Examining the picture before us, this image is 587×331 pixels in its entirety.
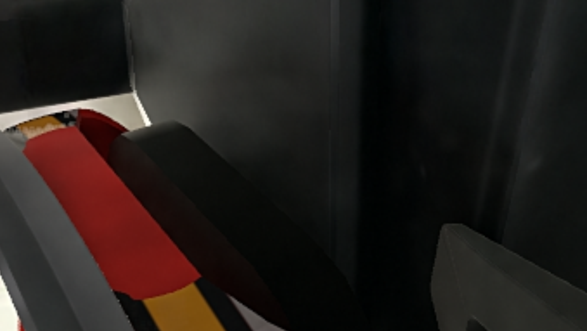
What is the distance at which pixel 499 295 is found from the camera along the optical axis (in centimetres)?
10.0

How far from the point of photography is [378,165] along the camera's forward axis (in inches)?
5.80

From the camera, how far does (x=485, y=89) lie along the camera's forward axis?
11.0cm

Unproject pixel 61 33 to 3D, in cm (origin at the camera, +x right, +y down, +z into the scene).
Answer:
(-7.1, -4.0, 21.6)

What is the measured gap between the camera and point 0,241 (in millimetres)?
115

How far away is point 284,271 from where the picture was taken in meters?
0.134

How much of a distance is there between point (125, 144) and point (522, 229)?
0.315 feet

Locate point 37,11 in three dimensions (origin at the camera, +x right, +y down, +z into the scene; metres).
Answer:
(-0.076, -0.046, 0.211)

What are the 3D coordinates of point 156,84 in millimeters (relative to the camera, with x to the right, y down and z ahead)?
(-39, -23, 207)

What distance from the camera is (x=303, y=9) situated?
0.138 meters

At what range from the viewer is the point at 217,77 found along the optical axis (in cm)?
17.5

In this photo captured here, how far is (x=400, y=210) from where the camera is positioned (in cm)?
14.2

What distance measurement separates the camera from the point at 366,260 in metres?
0.157
